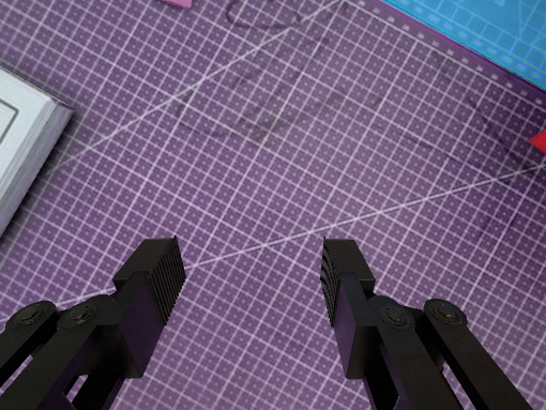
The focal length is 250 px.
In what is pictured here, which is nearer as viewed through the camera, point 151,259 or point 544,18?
point 151,259

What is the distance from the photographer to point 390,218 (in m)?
0.147

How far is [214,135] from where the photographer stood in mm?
147

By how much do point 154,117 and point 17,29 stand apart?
9.6cm

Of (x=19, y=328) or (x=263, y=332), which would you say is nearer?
(x=19, y=328)

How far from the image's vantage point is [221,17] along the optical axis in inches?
5.78

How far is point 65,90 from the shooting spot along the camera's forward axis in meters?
0.147

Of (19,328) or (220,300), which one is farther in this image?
(220,300)

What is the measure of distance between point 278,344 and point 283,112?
136mm

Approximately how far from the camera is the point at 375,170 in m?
0.147

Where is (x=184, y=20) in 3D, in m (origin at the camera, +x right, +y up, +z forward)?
(-0.052, 0.109, 0.147)

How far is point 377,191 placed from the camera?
0.147m

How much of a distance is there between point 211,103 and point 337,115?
0.245 ft

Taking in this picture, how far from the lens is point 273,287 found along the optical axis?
146 millimetres

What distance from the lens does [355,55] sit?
0.481 feet

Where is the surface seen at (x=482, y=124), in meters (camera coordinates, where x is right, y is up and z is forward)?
(0.123, 0.047, 0.147)

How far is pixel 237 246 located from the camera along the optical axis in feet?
0.481

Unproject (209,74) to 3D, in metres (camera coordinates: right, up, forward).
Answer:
(-0.037, 0.077, 0.147)

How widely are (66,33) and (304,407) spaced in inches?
10.25

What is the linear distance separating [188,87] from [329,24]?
0.297 ft
